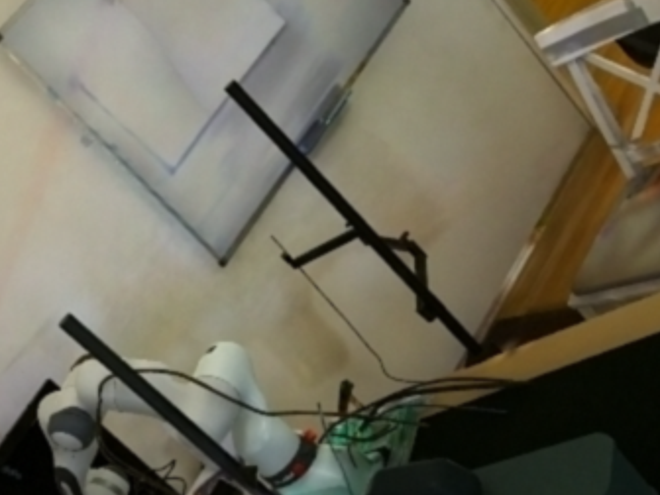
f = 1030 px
range to point (x=207, y=413) - 1.90 meters.
depth at point (x=50, y=40) - 2.87 meters.
point (x=472, y=134) depth (from camera) - 3.88 meters.
range to point (x=65, y=242) - 2.83 meters.
straight-line distance point (x=50, y=40) to point (x=148, y=75) - 0.32 meters.
point (x=140, y=238) z distance from camera - 2.98 meters.
direct distance point (x=472, y=134)–point (x=140, y=238) - 1.45 meters.
distance camera to point (x=144, y=93) - 3.04 meters.
